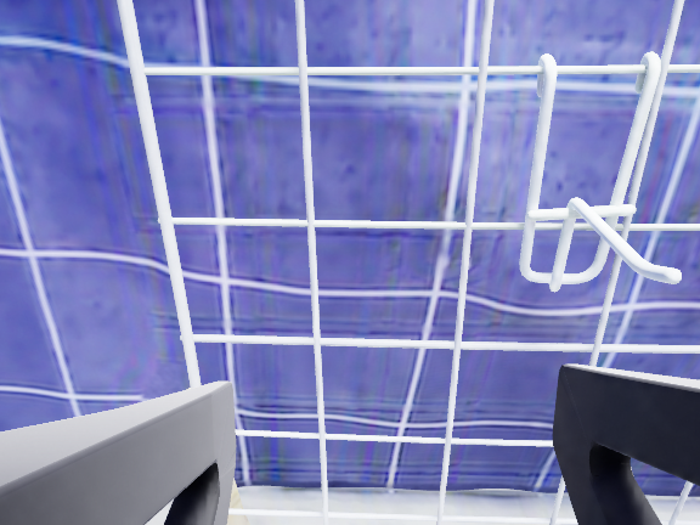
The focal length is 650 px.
What distance is the white hook at [594, 219] from the camera at? Answer: 7.1 inches.
What distance is the white wire grid rack at [168, 229] from the camera at? Answer: 8.4 inches.
What distance is the spot at [345, 259] from the camera at? Answer: 12.2 inches.
What distance is the spot at [295, 405] from the camera at? Answer: 15.9 inches.
What distance is the spot at [106, 73] from the camera at? Answer: 10.3 inches.
What distance is the spot at [634, 238] from the camera at? Answer: 12.4 inches.
